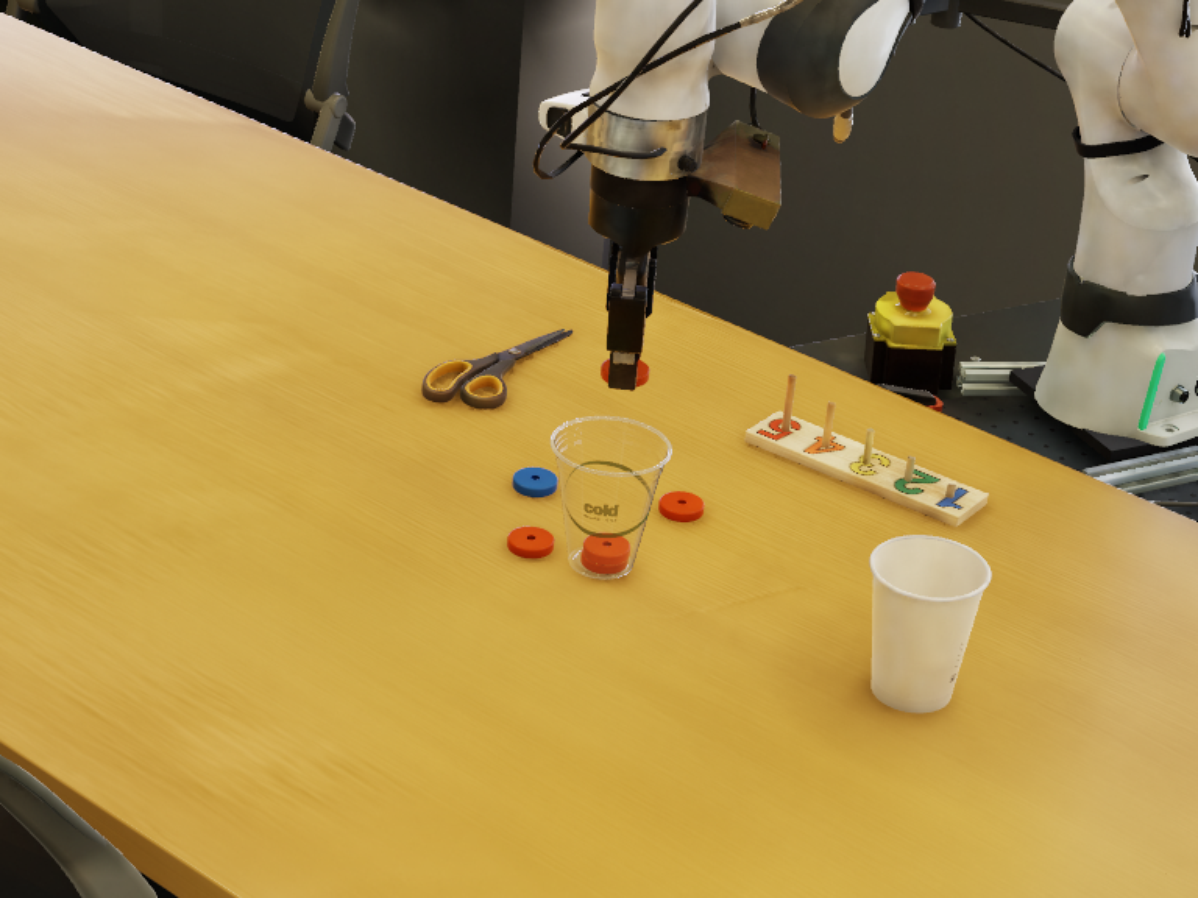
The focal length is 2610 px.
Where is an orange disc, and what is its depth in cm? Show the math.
Position in the image: (673, 510)
Edge pixels: (658, 506), (704, 506)
Apparent size = 704 - 658 = 46 px
Real size ≈ 3.9 cm
Distance from the camera = focal length · real size / apparent size = 2610 · 3.9 / 46 = 221.3 cm
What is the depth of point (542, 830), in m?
1.775
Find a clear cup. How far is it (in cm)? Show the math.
Position in the image: (595, 454)
Edge pixels: (606, 416), (630, 570)
Apparent size = √((630 - 606)² + (570 - 416)²) = 156 px
Real size ≈ 12.4 cm
Distance from the camera = focal length · real size / apparent size = 2610 · 12.4 / 156 = 207.5 cm
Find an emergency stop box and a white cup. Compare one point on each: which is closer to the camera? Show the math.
Emergency stop box: at (902, 343), depth ≈ 256.7 cm
White cup: at (927, 594), depth ≈ 196.1 cm
Compare the depths: 196.1 < 256.7
Closer to the camera: white cup
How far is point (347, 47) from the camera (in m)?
2.831
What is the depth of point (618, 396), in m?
2.337
